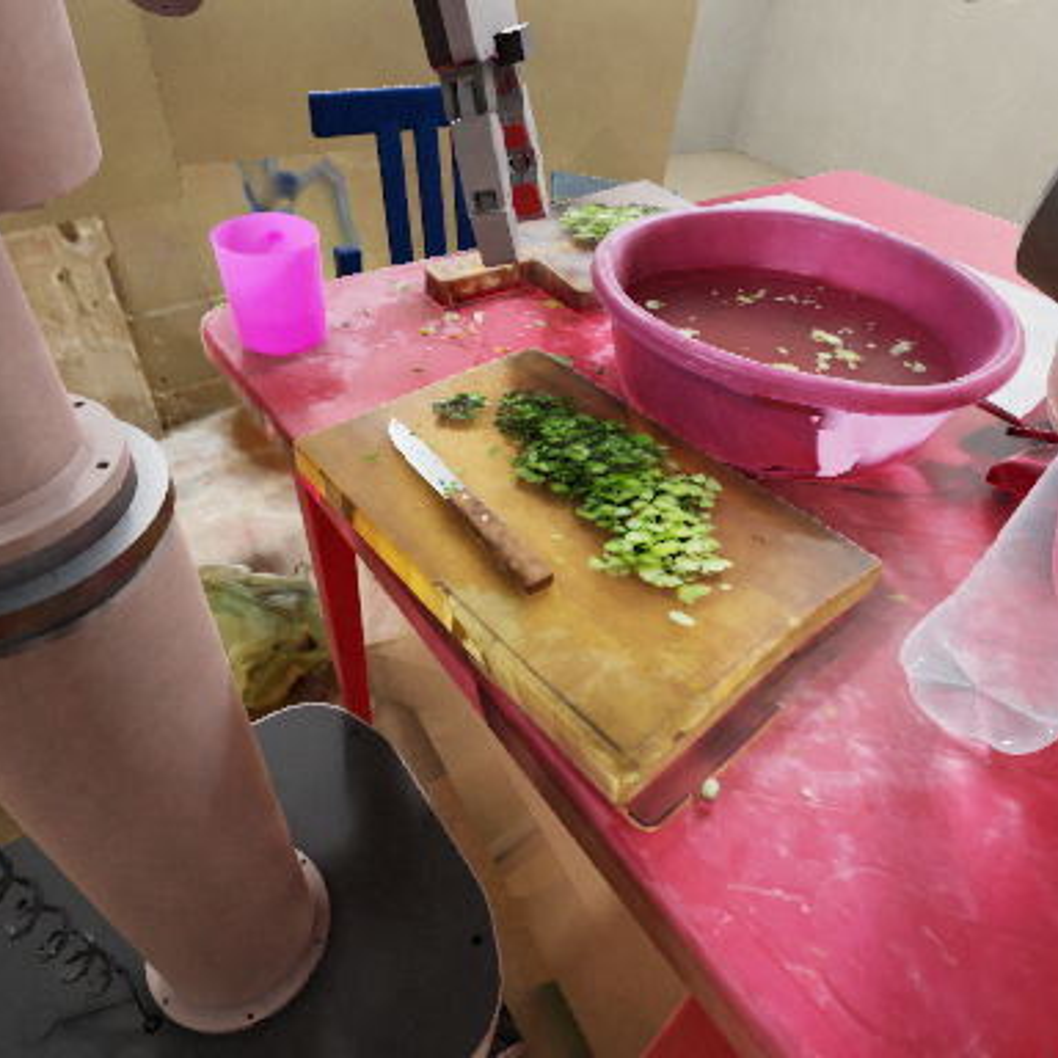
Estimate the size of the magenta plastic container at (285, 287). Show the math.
Actual size ≈ 13.6 cm
Opposite edges: (257, 212), (297, 352)
Size in the image = sqrt((297 - 257)^2 + (352 - 212)^2) = 146 px
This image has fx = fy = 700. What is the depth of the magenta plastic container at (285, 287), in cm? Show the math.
Depth = focal length * actual size / size in the image = 700 * 13.6 / 146 = 65.2 cm
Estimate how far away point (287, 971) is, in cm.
72.9
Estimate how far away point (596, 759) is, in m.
0.36
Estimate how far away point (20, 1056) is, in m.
0.68
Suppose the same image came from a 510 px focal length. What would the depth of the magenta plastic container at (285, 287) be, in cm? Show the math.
Depth = focal length * actual size / size in the image = 510 * 13.6 / 146 = 47.5 cm
